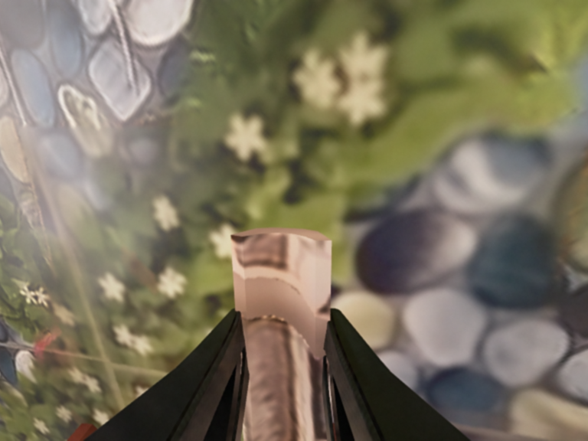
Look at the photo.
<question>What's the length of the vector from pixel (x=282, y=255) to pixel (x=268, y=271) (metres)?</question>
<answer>~0.007 m</answer>
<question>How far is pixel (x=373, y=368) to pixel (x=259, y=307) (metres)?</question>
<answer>~0.041 m</answer>
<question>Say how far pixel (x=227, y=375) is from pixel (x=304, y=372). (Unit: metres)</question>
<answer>~0.034 m</answer>
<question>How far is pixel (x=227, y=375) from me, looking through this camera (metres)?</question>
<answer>~0.069 m</answer>
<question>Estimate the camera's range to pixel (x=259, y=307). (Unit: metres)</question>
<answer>~0.091 m</answer>
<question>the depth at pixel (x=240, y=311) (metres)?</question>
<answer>~0.090 m</answer>
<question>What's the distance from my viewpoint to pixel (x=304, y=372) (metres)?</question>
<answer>~0.093 m</answer>
